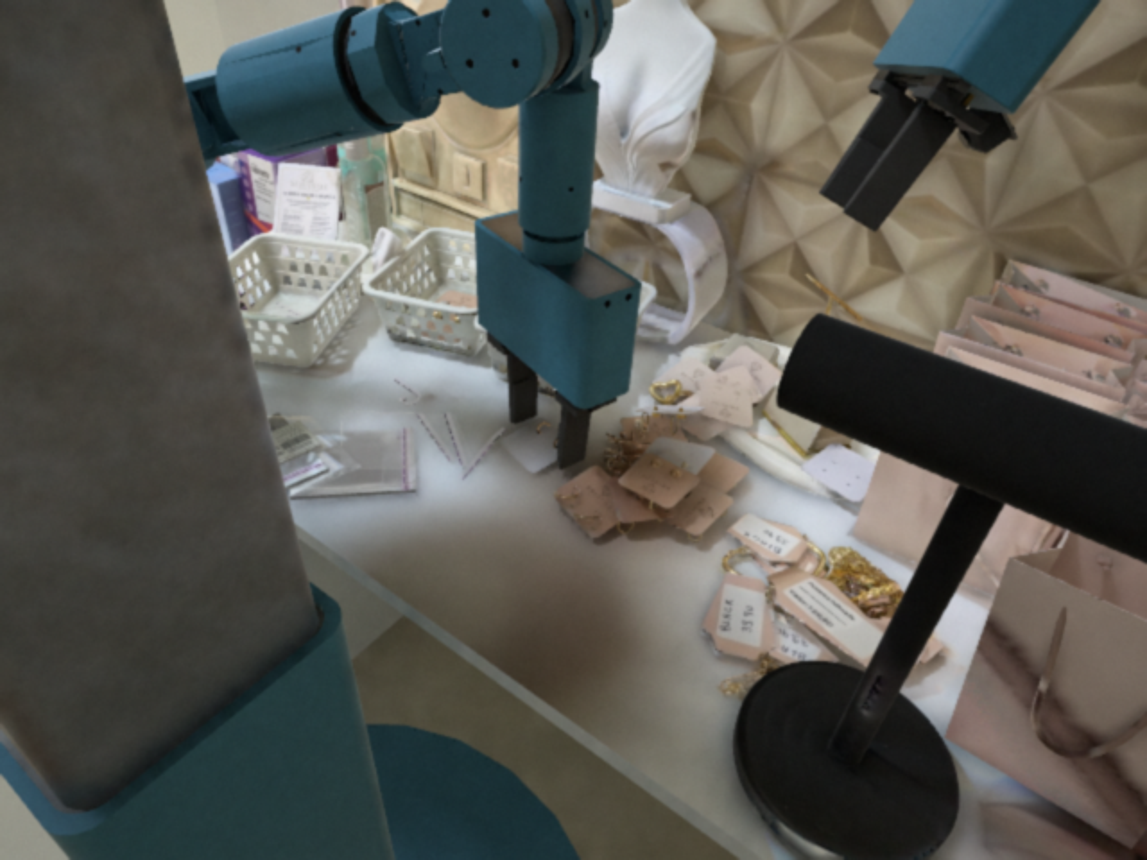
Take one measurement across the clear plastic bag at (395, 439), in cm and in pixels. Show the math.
True size ≈ 9.8 cm
Edge pixels: (340, 439), (465, 439)
Size in pixels = 465 - 340 = 125 px
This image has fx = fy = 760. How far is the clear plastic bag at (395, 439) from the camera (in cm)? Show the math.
Distance = focal length · true size / size in pixels = 760 · 9.8 / 125 = 59.6 cm
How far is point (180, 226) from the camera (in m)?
0.234
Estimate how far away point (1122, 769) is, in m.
0.368
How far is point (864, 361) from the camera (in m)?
0.283
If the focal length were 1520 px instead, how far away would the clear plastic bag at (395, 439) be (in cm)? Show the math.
Distance = focal length · true size / size in pixels = 1520 · 9.8 / 125 = 119.2 cm
